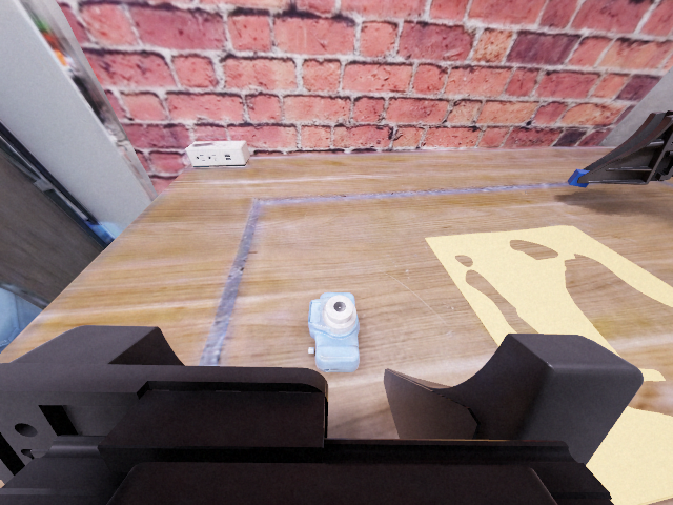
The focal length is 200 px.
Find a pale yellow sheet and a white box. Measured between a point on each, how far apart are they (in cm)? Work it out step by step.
Pale yellow sheet: pixel (517, 274), depth ≈ 30.2 cm
White box: pixel (220, 148), depth ≈ 53.0 cm
Gap in the image plane ≈ 64.5 cm
Depth gap = 53.0 − 30.2 = 22.8 cm
Distance = √(gap in the image plane² + depth gap²) = √(64.5² + 22.8²) = 68.4 cm
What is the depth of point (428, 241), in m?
0.351
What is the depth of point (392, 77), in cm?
54.1
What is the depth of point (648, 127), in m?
0.346
